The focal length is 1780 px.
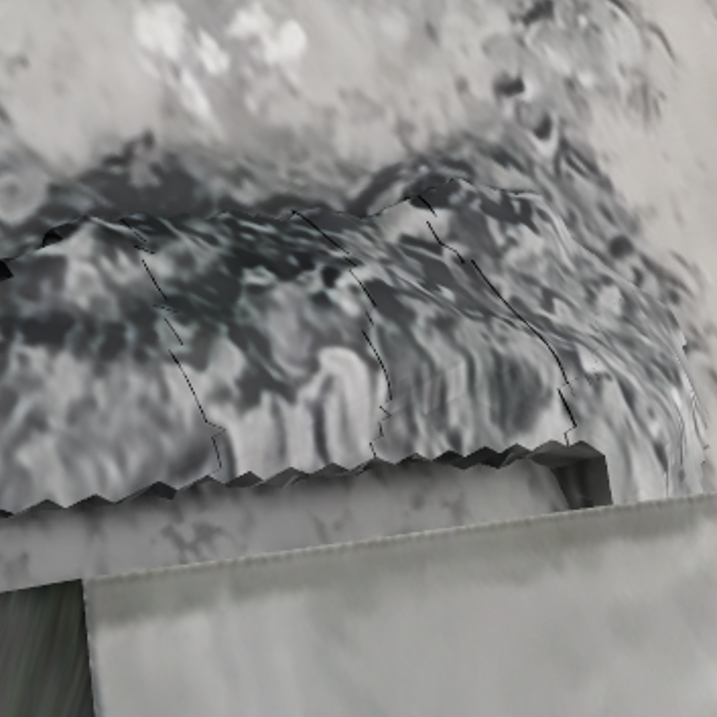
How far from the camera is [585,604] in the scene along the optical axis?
0.427 m

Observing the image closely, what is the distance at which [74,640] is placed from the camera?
35.0cm

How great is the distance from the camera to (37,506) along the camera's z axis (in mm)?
430

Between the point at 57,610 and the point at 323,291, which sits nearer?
the point at 57,610

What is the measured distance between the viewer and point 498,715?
40.2cm

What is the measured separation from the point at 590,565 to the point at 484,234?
0.447ft

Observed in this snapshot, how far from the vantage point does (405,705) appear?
38.7 centimetres

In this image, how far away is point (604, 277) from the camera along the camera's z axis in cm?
56.6

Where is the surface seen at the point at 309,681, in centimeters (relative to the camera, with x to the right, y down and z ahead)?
(-1.0, 6.6, 37.4)

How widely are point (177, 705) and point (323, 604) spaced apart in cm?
4.1

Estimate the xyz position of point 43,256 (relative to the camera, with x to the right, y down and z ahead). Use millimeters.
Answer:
(-78, -25, 445)

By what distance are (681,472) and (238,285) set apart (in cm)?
17.3

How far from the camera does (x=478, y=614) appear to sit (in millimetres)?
406

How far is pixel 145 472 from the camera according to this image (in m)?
0.440

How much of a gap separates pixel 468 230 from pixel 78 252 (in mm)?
132

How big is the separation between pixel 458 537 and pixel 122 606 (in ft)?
0.288

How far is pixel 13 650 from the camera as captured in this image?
368 millimetres

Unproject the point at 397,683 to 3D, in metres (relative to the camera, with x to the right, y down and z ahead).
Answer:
(0.008, 0.069, 0.387)
